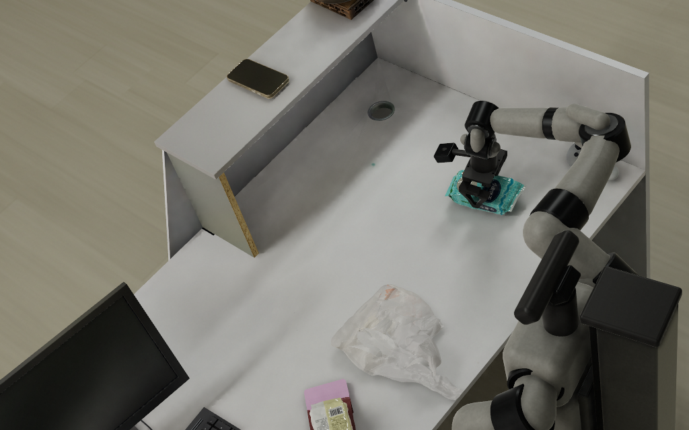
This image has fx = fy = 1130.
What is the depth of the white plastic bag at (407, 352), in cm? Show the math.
Actual span ~ 16.8 cm
Edges: (386, 377), (437, 317)
Span in pixels = sqrt((437 - 386)**2 + (377 - 317)**2) = 79 px
Distance = focal length * actual span / span in pixels = 1130 * 16.8 / 79 = 240.3 cm
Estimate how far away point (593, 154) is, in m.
2.068
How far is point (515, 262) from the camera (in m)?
2.436
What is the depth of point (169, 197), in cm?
256.4
